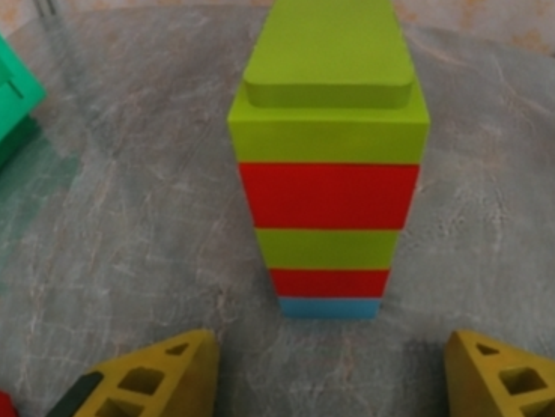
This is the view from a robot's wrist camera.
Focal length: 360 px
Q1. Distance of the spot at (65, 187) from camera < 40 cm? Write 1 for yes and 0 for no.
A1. 1

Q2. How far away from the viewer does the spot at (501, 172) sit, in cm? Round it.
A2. It's 15 cm away.

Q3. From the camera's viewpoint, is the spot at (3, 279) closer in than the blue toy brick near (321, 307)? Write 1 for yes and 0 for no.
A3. 0

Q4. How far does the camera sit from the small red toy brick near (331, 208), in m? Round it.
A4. Close to 0.07 m.

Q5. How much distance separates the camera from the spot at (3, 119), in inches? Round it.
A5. It's 7 in away.

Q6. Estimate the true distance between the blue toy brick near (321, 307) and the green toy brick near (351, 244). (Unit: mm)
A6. It's about 40 mm.

